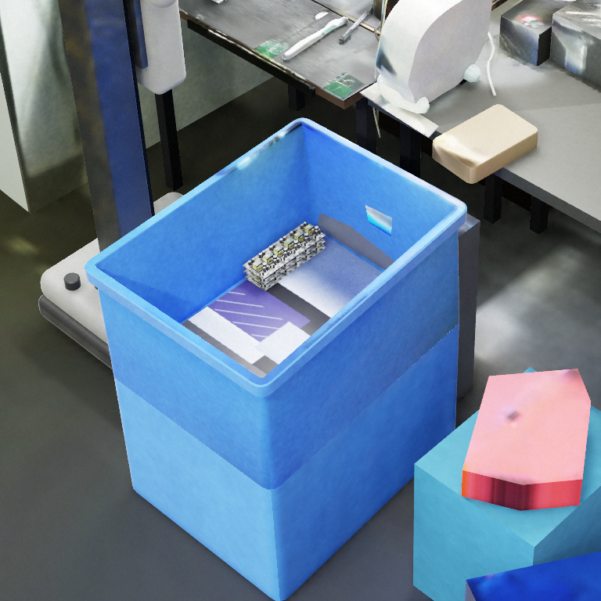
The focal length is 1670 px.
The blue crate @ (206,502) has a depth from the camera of 3.64 m.
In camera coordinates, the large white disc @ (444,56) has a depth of 3.58 m.
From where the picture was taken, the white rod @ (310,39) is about 3.85 m away.
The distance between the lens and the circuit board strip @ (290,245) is 3.83 m.
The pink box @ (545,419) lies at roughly 3.36 m from the camera.
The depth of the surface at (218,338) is 3.70 m.
